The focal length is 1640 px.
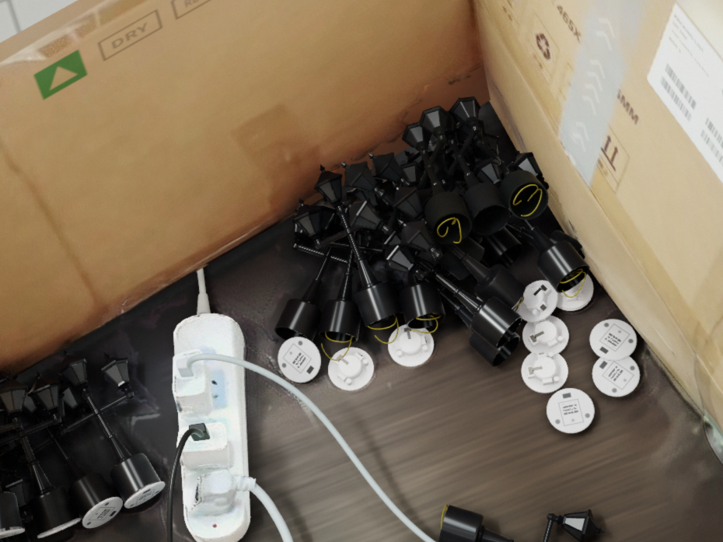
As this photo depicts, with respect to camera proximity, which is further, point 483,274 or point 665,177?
point 483,274

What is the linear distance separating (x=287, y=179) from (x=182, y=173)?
0.124 meters

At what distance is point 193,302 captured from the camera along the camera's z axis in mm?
1430

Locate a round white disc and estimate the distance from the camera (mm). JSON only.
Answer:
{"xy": [564, 408], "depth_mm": 1348}

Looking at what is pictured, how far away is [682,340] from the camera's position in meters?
1.197

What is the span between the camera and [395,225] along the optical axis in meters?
1.404

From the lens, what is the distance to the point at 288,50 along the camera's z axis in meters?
1.239

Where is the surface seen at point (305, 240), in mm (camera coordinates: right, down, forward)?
(-49, -27, 1445)

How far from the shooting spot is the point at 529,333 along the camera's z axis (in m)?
1.385

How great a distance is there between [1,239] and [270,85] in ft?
0.769

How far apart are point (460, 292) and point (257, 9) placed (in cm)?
30.9

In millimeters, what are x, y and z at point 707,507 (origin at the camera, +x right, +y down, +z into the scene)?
(276, 188, 1314)

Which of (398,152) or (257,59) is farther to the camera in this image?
(398,152)

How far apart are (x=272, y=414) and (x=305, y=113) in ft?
0.839

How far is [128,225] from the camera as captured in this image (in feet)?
4.302

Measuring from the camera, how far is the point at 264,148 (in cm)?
133.2

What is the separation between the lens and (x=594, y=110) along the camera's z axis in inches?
46.60

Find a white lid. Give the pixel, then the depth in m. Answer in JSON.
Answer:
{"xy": [354, 378], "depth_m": 1.383}

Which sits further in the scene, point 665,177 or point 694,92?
point 665,177
